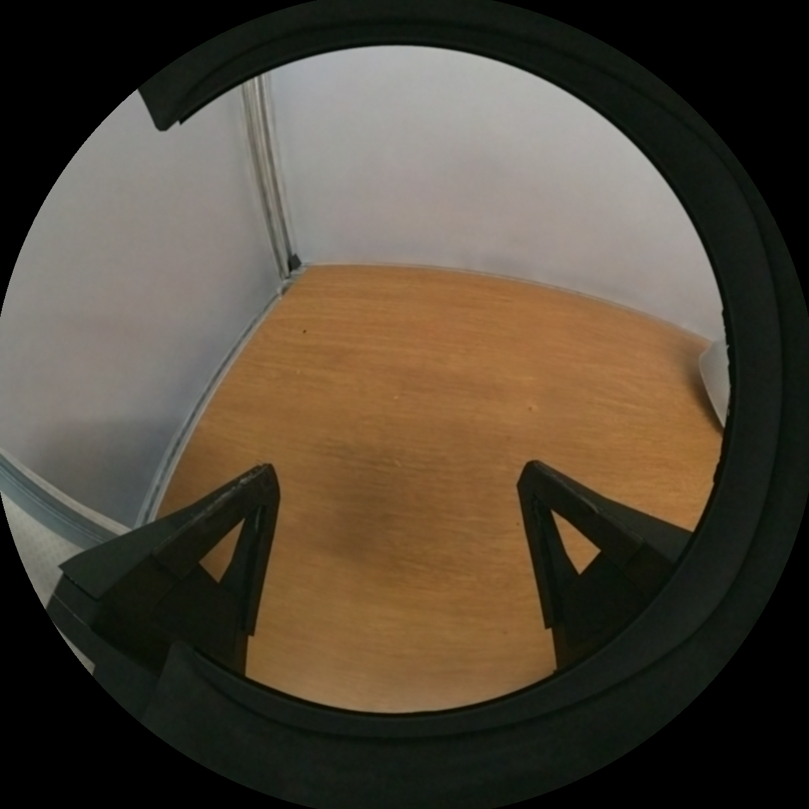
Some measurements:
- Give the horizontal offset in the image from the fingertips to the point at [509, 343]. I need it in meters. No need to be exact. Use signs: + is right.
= 0.12
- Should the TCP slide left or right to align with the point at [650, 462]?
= right
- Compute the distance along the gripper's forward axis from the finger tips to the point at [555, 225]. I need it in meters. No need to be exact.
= 0.34
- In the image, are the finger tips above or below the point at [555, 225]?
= below
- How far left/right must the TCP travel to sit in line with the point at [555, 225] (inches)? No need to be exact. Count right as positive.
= 9
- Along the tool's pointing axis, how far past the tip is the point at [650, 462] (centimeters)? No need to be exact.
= 7
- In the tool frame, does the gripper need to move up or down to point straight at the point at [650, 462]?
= down
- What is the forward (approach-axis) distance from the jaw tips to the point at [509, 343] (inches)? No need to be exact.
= 8
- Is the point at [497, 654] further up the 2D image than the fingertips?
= no
